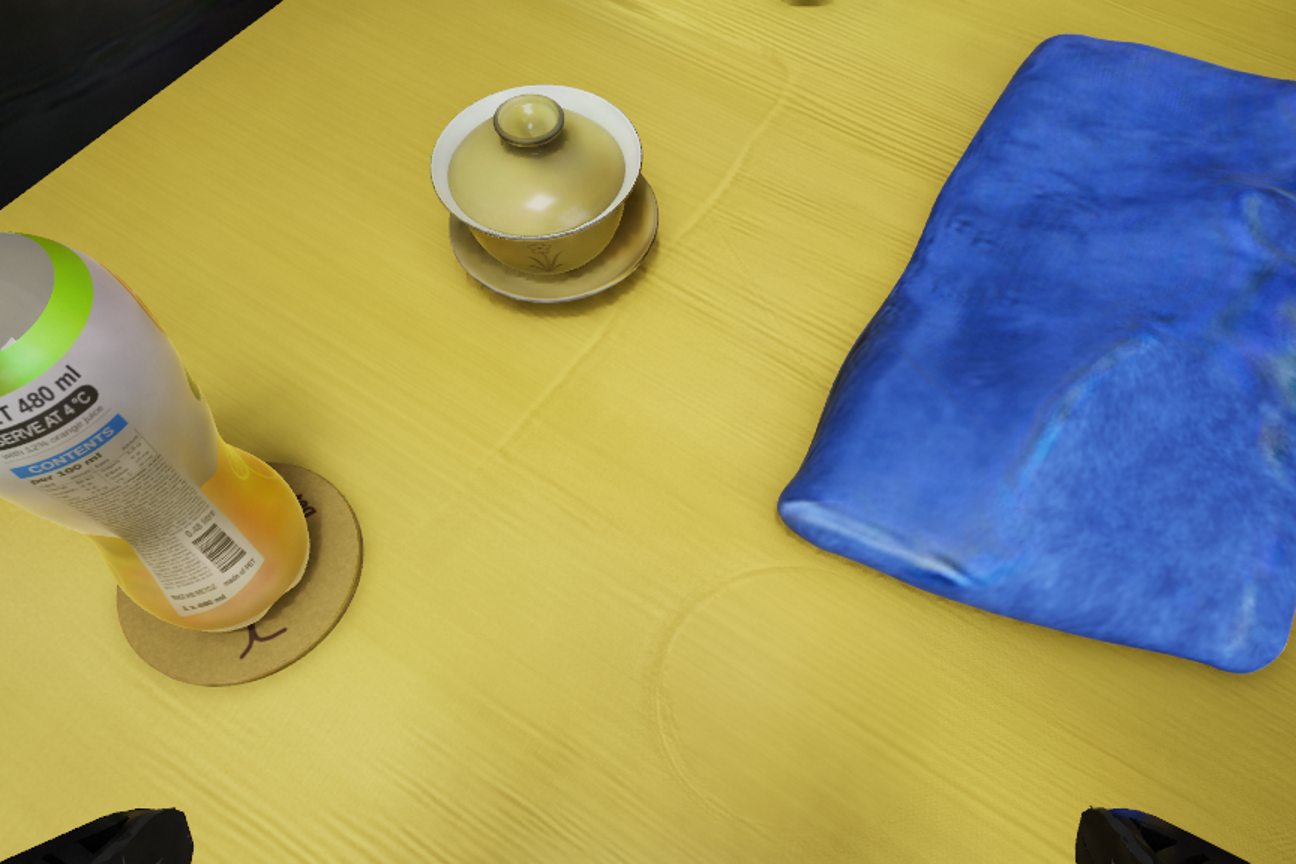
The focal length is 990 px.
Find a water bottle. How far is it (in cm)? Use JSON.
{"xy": [74, 344], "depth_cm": 24.8}
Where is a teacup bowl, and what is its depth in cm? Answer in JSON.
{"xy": [542, 261], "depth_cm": 43.5}
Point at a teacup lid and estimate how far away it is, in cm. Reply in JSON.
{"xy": [509, 158], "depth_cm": 41.8}
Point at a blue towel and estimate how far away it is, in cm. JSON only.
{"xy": [1145, 383], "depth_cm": 39.6}
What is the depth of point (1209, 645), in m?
0.375
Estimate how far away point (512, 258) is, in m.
0.436
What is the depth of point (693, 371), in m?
0.448
